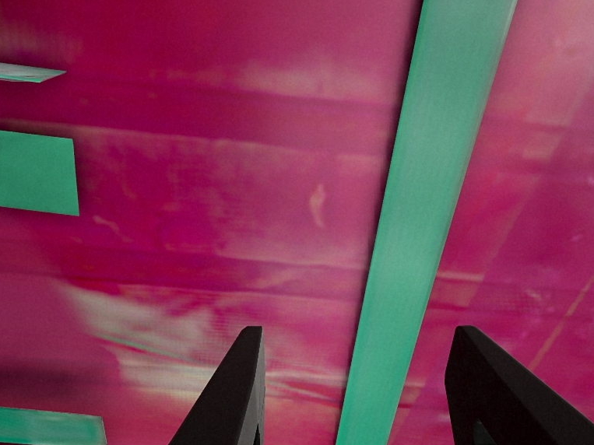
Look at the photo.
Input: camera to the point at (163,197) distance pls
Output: The estimated depth of the point at (163,197) from the camera is 11.0 cm.
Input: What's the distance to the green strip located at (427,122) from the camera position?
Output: Measured from the camera, the green strip located at (427,122) is 9.8 cm away.
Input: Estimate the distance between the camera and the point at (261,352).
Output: The z-distance from the camera to the point at (261,352) is 8.4 cm.
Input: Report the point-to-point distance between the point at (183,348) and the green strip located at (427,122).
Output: In the real scene, the point at (183,348) and the green strip located at (427,122) are separated by 8.5 cm, point to point.
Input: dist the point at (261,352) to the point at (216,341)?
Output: As the crow flies, the point at (261,352) to the point at (216,341) is 5.4 cm.
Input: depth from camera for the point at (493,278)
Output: In this image, the depth of the point at (493,278) is roughly 12.2 cm.
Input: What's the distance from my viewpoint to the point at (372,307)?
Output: The distance between the lens and the point at (372,307) is 12.5 cm.
